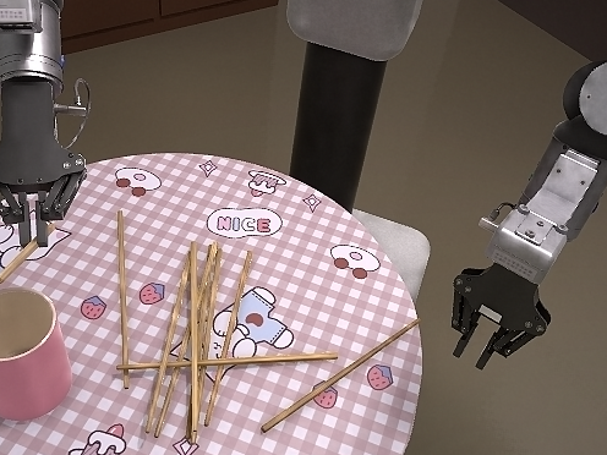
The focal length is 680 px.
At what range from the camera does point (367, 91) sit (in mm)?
1040

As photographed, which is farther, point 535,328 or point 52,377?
point 52,377

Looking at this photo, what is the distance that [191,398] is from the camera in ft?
2.348

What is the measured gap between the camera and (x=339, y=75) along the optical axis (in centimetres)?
100.9

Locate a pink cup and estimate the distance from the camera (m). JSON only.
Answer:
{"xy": [26, 378], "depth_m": 0.636}

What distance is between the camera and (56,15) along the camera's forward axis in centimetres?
62.7

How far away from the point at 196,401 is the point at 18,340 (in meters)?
0.202

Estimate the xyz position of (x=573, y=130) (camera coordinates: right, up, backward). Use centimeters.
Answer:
(21.7, 7.8, -54.0)

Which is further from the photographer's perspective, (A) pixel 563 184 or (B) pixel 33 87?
(B) pixel 33 87

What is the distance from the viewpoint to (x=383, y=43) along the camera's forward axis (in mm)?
934

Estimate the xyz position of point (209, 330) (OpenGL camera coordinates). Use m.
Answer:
(-0.106, -0.118, -0.775)

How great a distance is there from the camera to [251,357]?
75.1cm

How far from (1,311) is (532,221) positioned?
1.676ft

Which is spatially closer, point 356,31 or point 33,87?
point 33,87

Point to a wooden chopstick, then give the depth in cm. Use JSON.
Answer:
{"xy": [6, 272], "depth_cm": 44.4}

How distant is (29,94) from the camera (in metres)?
0.590

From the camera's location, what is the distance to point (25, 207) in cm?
56.6

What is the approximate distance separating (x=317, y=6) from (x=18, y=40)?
45.3 centimetres

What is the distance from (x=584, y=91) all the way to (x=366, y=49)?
1.551 ft
